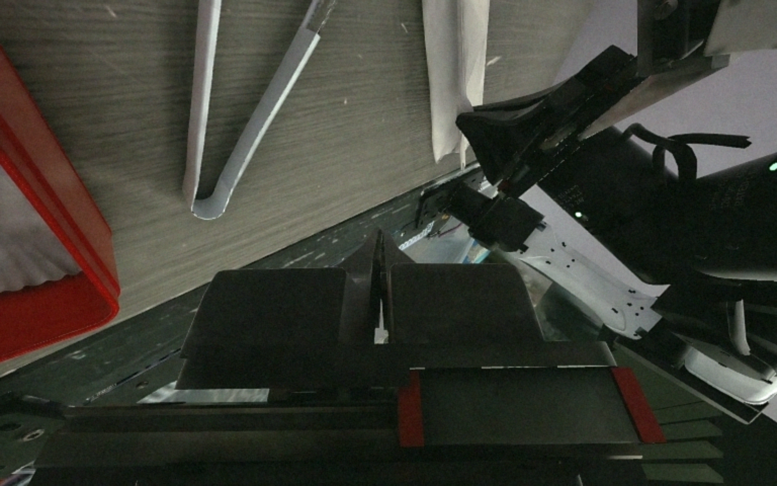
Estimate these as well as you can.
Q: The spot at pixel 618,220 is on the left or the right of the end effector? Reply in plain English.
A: For alignment with the spot at pixel 618,220, the direction of travel is right.
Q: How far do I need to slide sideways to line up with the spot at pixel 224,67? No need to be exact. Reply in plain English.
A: The left/right displacement of the spot at pixel 224,67 relative to the tool tip is 9 centimeters left.
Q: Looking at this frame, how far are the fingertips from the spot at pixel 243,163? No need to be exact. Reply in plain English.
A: Measured at the fingertips, my distance to the spot at pixel 243,163 is 10 centimeters.
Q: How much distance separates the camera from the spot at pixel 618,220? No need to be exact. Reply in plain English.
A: In camera coordinates, the spot at pixel 618,220 has a depth of 16 centimeters.
